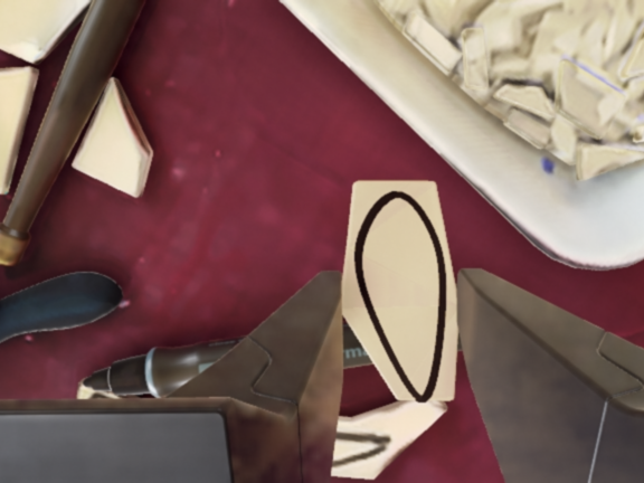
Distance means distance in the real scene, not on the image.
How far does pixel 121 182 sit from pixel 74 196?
1.8 centimetres

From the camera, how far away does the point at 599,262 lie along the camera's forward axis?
5.98 inches

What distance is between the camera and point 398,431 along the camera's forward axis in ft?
0.588

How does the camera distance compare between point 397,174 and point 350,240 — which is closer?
point 350,240

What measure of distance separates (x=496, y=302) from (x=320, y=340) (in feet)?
0.100

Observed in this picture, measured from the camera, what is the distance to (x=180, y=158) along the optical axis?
0.580ft

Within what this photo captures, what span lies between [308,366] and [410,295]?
0.046 m

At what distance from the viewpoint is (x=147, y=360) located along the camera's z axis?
0.169 meters

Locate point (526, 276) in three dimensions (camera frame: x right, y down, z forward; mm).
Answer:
(66, 11, 178)

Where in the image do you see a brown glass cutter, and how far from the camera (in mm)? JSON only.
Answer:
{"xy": [43, 167], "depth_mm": 166}

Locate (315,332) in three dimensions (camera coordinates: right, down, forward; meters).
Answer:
(-0.001, 0.013, 0.076)

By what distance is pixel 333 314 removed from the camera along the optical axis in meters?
0.084

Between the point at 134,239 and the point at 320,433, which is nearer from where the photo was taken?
the point at 320,433

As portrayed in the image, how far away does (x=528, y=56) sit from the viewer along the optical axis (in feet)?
0.519

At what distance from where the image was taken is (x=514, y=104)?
0.522 feet

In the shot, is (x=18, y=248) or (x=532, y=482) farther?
(x=18, y=248)

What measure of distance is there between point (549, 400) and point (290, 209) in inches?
4.65

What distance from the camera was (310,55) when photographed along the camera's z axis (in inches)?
6.83
